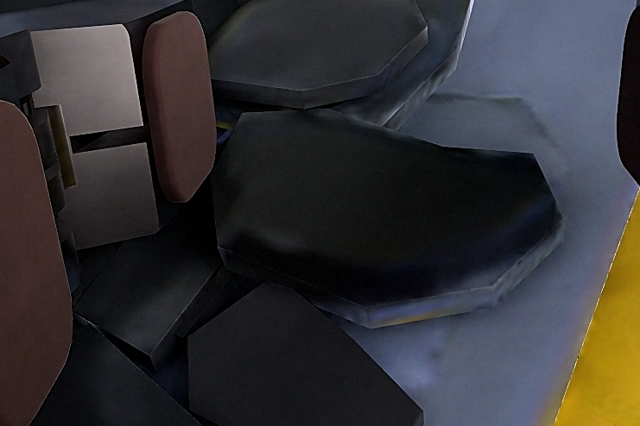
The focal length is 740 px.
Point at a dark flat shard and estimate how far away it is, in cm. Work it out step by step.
Position in the image: (351, 198)
Opposite edges: (212, 188), (542, 261)
Size in pixels = sqrt((542 - 212)^2 + (261 - 188)^2) = 338 px
True size ≈ 6.6 cm
Distance = focal length * true size / size in pixels = 740 * 6.6 / 338 = 14.4 cm
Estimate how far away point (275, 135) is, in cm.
15.6
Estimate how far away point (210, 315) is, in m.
0.14
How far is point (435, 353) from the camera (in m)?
0.13
